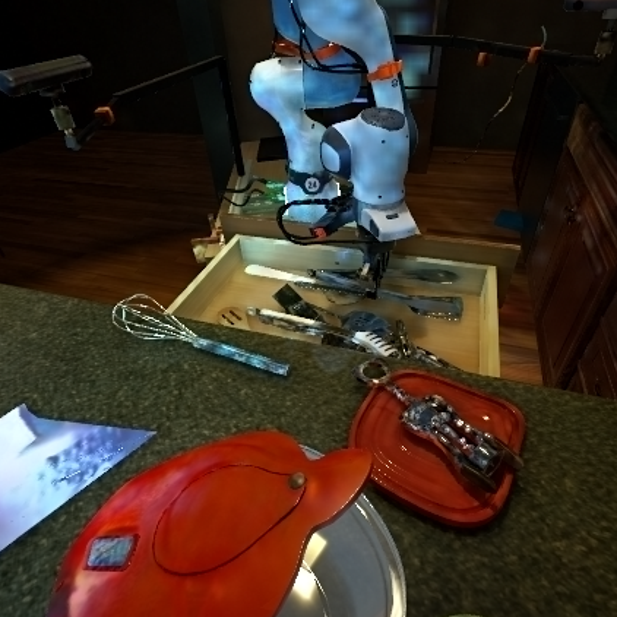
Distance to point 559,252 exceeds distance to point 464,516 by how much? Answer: 1.161 m
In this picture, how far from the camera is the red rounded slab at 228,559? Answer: 0.254 m
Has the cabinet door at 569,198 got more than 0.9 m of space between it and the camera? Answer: yes
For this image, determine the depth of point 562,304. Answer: 1.395 m
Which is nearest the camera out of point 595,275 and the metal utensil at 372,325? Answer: the metal utensil at 372,325
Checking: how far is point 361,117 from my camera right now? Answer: 0.610 m
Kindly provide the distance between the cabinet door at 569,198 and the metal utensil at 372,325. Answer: 1.210 m
